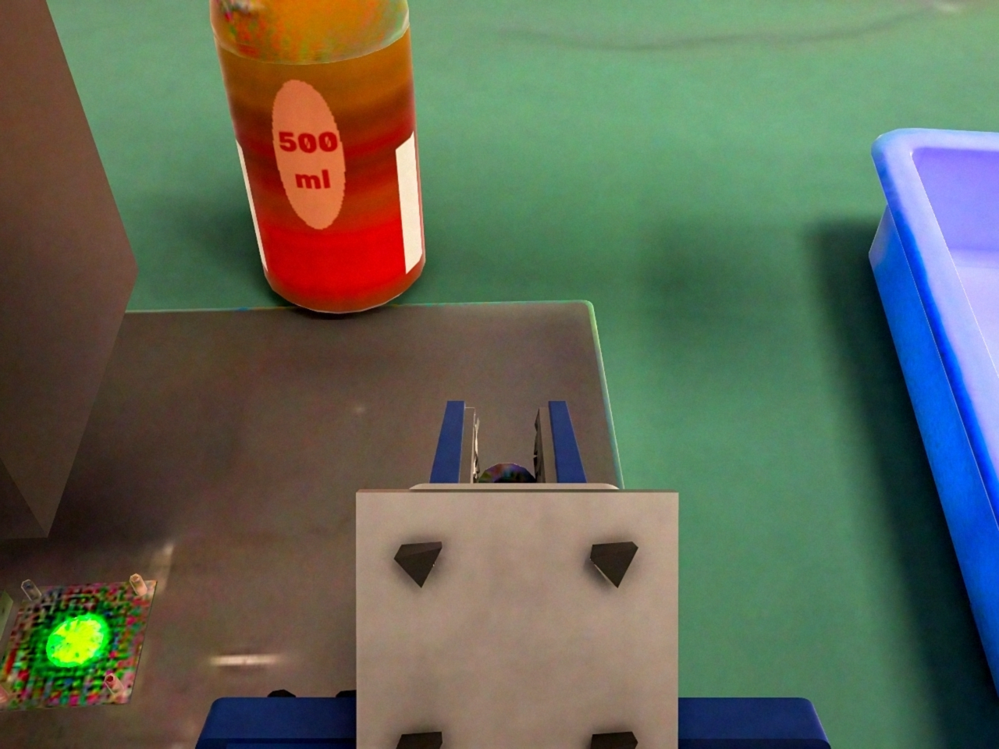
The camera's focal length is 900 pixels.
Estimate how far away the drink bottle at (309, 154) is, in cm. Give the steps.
True span ~ 7.0 cm
Edges: (240, 159), (418, 147)
Apparent span = sqrt((418 - 240)**2 + (159 - 147)**2) = 178 px
Depth = focal length * true span / apparent span = 900 * 7.0 / 178 = 35.4 cm
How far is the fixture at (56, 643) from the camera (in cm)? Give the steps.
True span ~ 4.2 cm
Edges: (7, 646), (144, 638)
Apparent span = sqrt((144 - 7)**2 + (646 - 638)**2) = 137 px
Depth = focal length * true span / apparent span = 900 * 4.2 / 137 = 27.6 cm
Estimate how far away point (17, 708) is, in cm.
26.8
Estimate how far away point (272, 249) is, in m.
0.372
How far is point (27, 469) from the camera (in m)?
0.164
